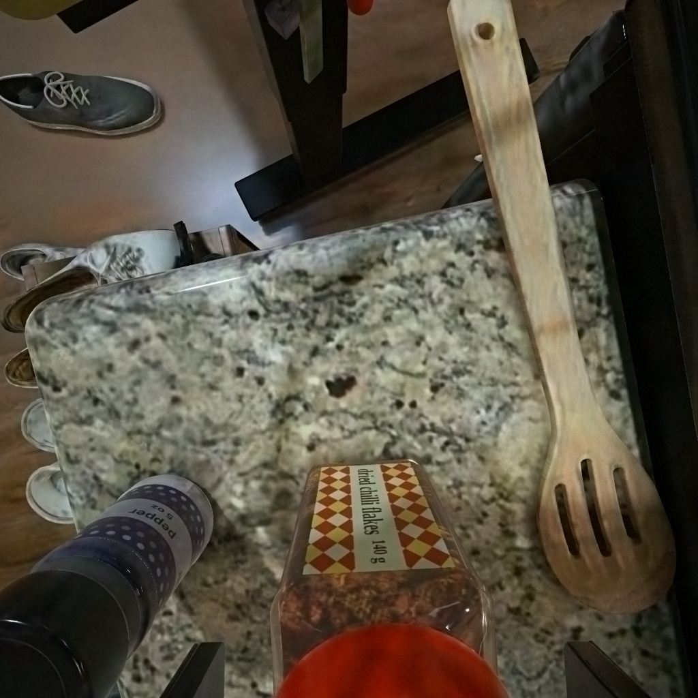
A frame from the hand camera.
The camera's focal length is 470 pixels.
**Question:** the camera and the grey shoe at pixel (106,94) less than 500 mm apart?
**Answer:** No.

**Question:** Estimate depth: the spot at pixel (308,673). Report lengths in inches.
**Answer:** It's roughly 3.8 in from the lens.

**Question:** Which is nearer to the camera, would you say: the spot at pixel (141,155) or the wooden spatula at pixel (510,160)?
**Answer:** Going with the wooden spatula at pixel (510,160).

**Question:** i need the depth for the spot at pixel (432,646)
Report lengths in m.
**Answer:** Depth: 0.098 m.

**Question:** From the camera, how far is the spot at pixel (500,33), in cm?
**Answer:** 21.1 cm.

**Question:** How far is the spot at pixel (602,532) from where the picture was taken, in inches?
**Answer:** Roughly 9.0 in.

